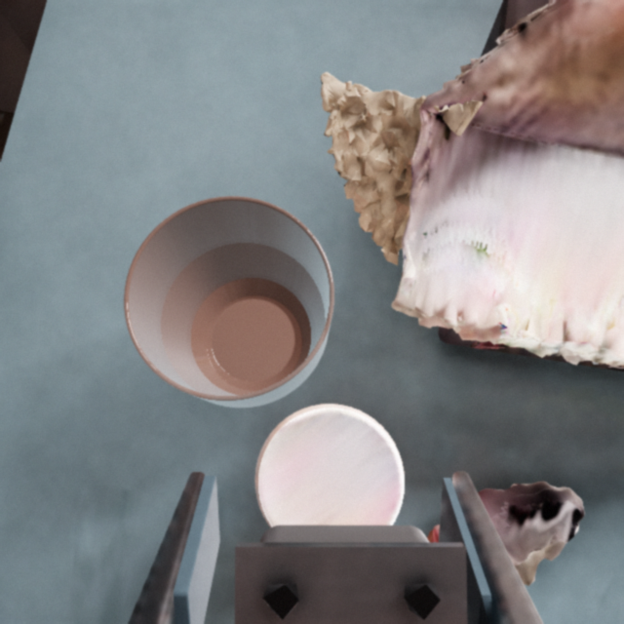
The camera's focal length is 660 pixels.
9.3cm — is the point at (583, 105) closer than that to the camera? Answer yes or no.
No
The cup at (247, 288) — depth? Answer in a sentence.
The range from the camera to the cup at (247, 288) is 28.4cm.
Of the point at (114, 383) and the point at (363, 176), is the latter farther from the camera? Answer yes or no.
No
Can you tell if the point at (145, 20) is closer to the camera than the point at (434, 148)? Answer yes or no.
No
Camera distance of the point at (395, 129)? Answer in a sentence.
The depth of the point at (395, 129) is 22.3cm.
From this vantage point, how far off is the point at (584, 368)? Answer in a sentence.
The estimated depth of the point at (584, 368) from the camera is 28.6cm.
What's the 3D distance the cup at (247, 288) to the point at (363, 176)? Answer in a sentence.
The cup at (247, 288) and the point at (363, 176) sit about 7.9cm from each other.
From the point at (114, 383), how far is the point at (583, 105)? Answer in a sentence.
The straight-line distance between the point at (114, 383) and the point at (583, 105) is 21.1cm.
